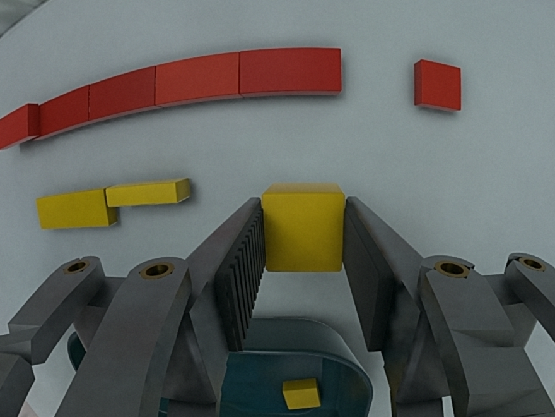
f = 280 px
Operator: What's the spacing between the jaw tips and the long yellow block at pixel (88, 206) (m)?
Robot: 0.168 meters.
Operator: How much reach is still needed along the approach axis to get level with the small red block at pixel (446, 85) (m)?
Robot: 0.059 meters.
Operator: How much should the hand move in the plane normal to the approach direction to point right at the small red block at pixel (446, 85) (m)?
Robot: 0.089 meters right, 0.073 meters up.
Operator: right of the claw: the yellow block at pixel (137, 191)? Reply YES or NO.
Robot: NO.
